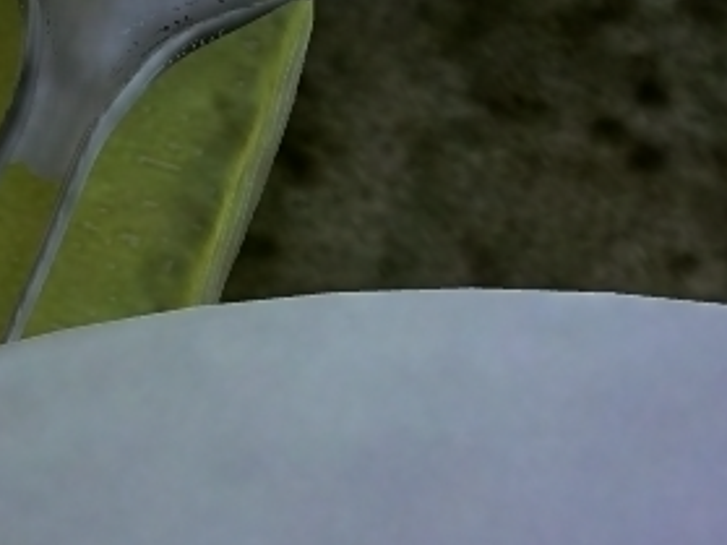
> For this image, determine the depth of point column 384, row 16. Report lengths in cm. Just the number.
65.8
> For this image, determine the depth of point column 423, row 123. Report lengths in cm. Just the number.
65.0
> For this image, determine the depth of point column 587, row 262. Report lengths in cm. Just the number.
64.1
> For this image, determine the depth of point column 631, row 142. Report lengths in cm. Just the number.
65.1
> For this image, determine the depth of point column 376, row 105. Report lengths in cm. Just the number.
65.1
